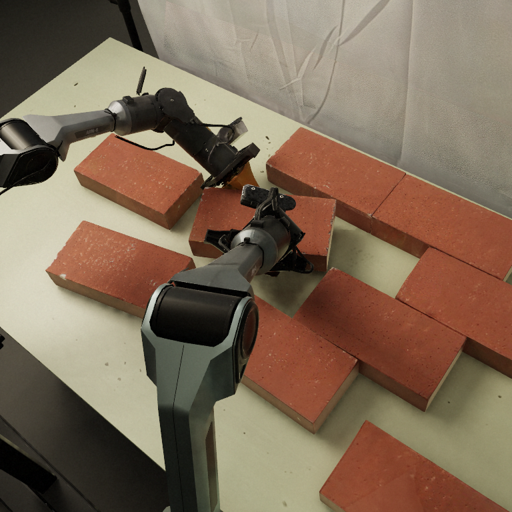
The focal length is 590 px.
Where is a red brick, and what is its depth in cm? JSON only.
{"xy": [372, 337], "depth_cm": 90.0}
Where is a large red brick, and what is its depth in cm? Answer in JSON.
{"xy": [287, 347], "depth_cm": 90.8}
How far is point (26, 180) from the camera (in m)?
0.863
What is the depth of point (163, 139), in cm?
127.8
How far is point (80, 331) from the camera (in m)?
1.026
